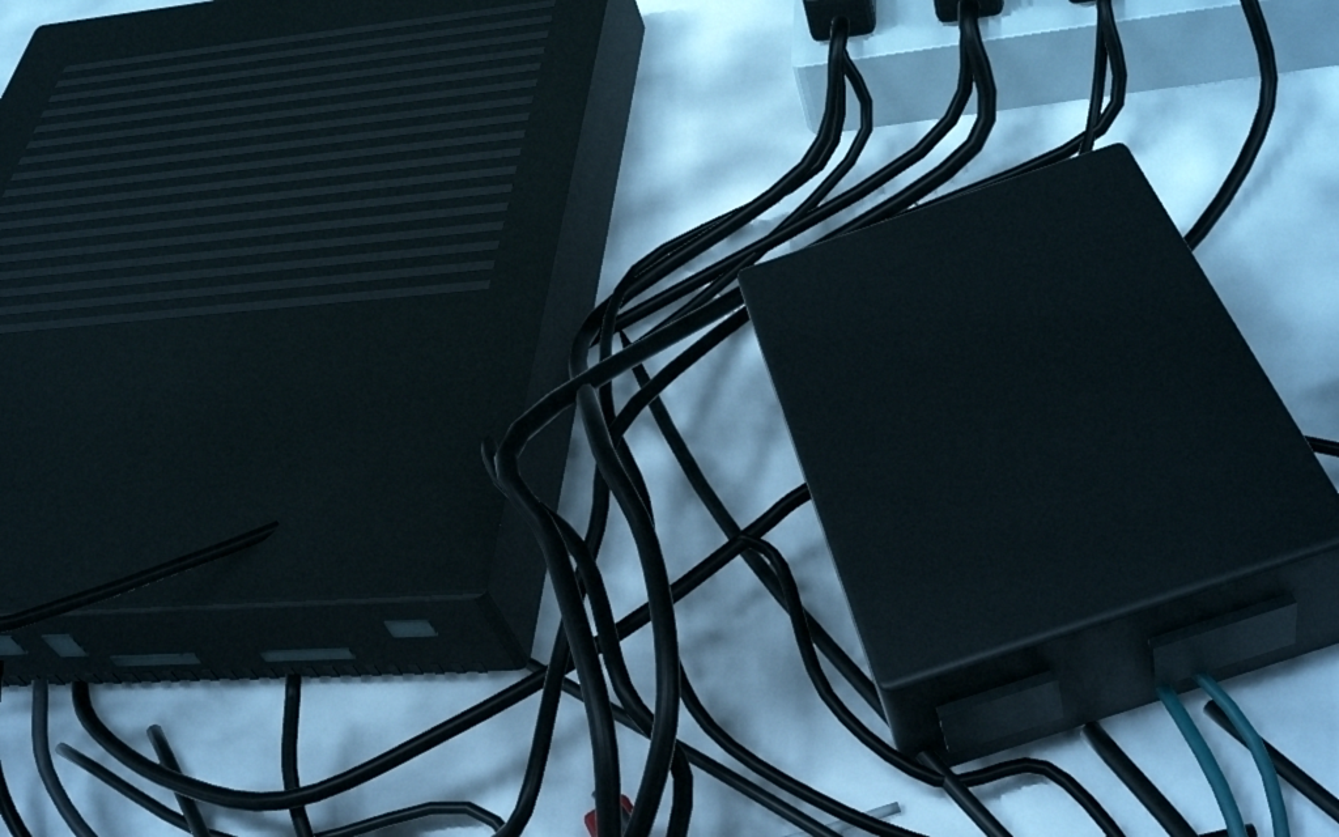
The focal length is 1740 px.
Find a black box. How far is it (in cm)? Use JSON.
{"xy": [1131, 487], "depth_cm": 45.6}
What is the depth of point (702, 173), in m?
0.65
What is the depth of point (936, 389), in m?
0.49
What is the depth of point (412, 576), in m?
0.50
